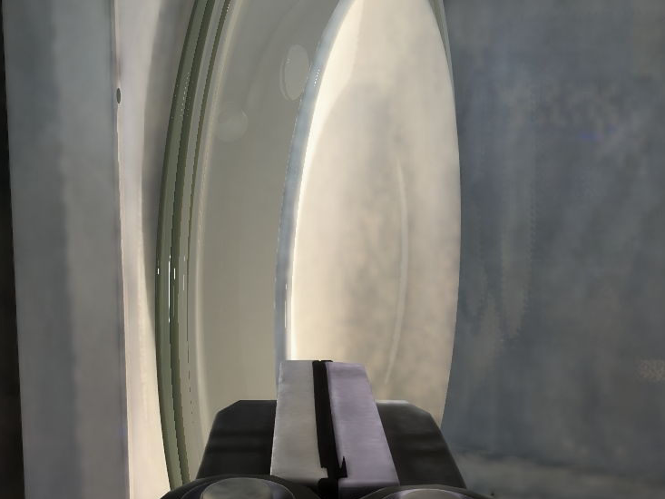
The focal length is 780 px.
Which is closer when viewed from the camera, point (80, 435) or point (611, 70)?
point (80, 435)

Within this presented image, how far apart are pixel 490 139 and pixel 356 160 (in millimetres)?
165

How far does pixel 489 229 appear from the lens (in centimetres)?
39.7

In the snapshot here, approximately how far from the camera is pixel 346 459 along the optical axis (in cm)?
6.5

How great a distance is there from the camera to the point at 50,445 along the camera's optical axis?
16.5cm

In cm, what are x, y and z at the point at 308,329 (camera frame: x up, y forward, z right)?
(-2.2, 21.1, -0.7)

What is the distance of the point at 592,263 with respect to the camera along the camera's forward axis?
382 mm

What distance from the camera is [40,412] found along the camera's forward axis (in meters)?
0.165

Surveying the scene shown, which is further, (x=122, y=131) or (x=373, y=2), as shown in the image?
(x=373, y=2)

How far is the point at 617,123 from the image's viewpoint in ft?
1.214

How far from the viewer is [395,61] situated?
10.34 inches

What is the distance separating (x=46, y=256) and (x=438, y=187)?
0.193 m

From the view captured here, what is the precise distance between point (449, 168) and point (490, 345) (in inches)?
4.74

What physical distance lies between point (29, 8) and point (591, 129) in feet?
0.945

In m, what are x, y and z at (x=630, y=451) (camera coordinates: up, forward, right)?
(-0.098, 0.388, 0.145)

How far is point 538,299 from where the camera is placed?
0.393m

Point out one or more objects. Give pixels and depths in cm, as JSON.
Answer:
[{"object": "white plate", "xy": [333, 282], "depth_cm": 23.1}]

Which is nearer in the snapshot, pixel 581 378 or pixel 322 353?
pixel 322 353
